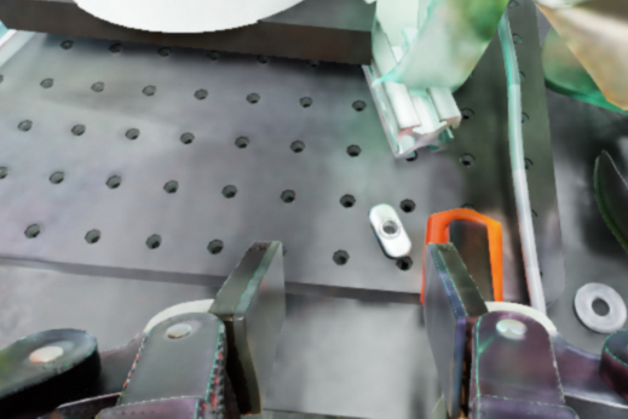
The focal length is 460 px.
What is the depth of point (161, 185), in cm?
19.9
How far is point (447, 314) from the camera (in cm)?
9.0
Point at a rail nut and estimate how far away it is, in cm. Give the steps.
Pixel: (396, 251)
Edges: (376, 205), (402, 257)
Size in the image = sqrt((402 - 376)^2 + (257 - 205)^2) = 58 px
Actual size: about 2.5 cm
Depth = focal length * actual size / size in the image = 460 * 2.5 / 58 = 19.8 cm
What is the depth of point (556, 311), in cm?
18.7
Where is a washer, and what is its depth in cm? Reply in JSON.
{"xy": [586, 298], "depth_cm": 18.5}
